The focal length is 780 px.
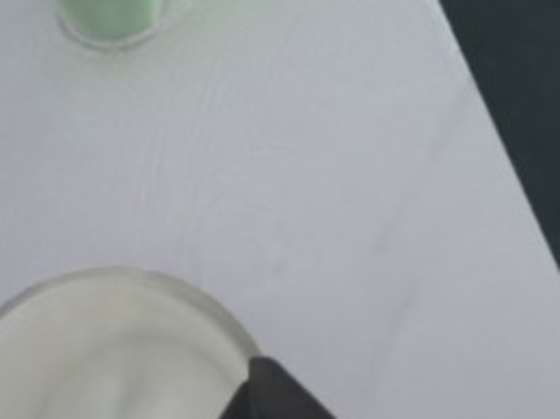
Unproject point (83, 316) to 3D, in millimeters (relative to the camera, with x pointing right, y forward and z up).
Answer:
(-58, 226, -31)

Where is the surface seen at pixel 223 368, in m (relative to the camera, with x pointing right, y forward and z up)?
(-0.019, 0.266, -0.054)

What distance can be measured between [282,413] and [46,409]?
0.21 meters

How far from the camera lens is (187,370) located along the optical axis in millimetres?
270

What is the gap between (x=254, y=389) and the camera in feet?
0.24

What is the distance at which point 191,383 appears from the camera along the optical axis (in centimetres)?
26.9

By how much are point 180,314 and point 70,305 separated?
3.1 cm

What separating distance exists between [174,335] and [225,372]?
0.02 metres

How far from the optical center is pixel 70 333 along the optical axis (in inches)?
9.28

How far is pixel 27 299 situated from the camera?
0.19m

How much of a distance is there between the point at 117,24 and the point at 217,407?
15.1cm

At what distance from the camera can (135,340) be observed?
0.27 metres

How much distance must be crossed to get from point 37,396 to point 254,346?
0.10 metres

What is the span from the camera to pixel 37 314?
203 millimetres

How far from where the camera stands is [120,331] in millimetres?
259

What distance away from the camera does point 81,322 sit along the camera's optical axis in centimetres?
23.1

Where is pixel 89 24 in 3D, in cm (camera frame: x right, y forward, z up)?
(-7.5, 30.1, 7.3)
